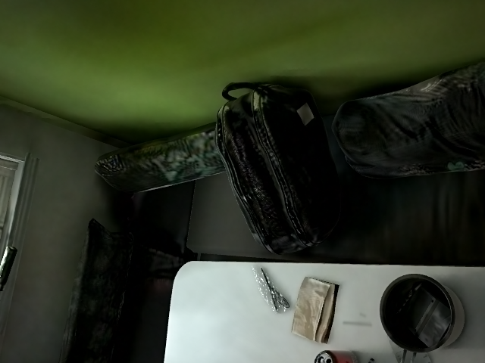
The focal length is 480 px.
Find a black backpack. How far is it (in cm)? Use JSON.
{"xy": [267, 128], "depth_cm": 146.1}
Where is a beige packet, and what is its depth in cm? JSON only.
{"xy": [313, 292], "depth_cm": 138.7}
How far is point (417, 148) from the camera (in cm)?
139.4
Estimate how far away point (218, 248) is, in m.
2.00
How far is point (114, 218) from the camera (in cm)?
248.0
